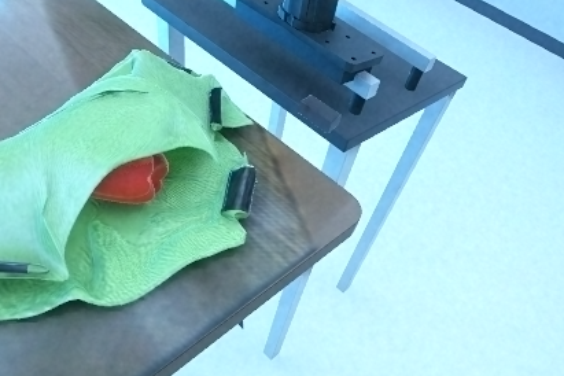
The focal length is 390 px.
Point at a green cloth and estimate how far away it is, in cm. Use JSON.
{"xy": [36, 265], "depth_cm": 18.4}
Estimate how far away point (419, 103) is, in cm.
56.1
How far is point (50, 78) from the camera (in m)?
0.313
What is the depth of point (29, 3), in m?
0.377
